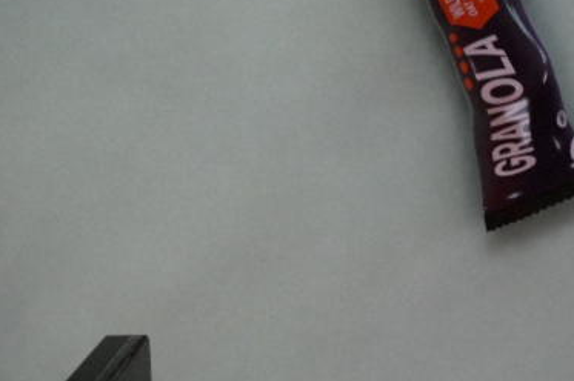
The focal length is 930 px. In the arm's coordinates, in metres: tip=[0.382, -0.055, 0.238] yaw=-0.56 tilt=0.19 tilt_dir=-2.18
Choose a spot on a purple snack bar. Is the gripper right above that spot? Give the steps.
Purple snack bar: at (496, 49)
Going straight down, the gripper lands at: (391, 70)
Gap right in the image ~ 0.038 m
Gap up in the image ~ 0.014 m
Image right, in the arm's axes = (cos(yaw), sin(yaw)) = (cos(-0.56), sin(-0.56)) = (0.847, -0.531)
Image up, in the arm's axes = (-sin(yaw), cos(yaw)) = (0.531, 0.847)
Move = gap right * image right + gap up * image up = 0.038 * (0.847, -0.531) + 0.014 * (0.531, 0.847) = (0.040, -0.008) m
Goal = tip + move = (0.382, -0.055) + (0.040, -0.008) = (0.422, -0.063) m
Length of the move = sqrt(0.040**2 + (-0.008)**2) = 0.041 m
Lined up (within 0.02 m)? 0.041 >= 0.02, so no
